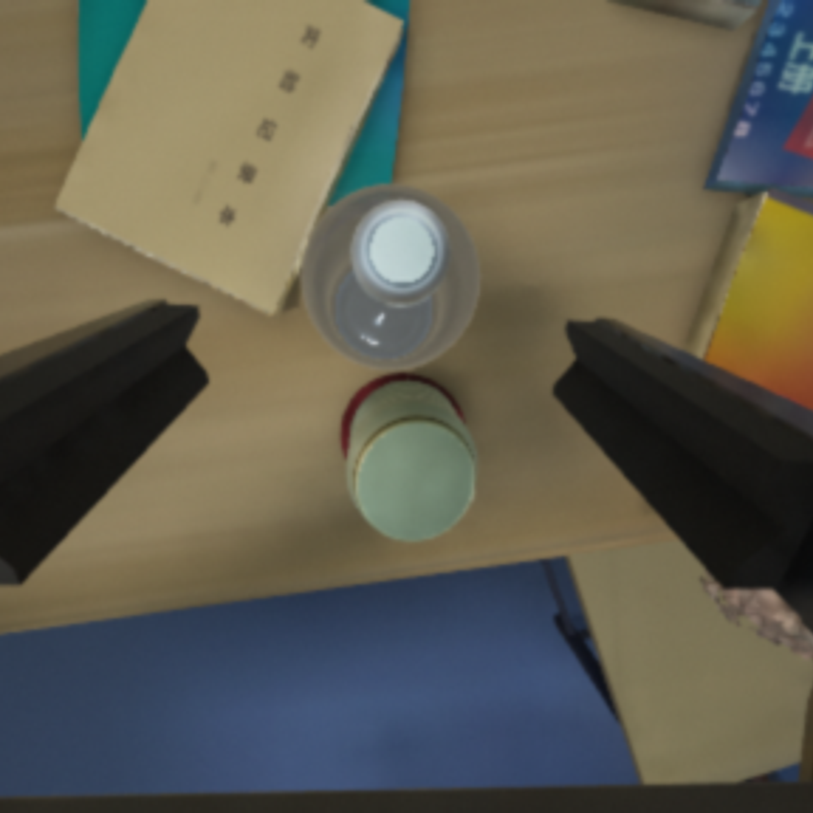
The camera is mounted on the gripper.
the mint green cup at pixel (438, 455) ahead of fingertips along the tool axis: 2.4 in
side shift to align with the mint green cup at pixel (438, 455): right by 1.0 in
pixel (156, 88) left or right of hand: left
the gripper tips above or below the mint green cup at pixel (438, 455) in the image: above
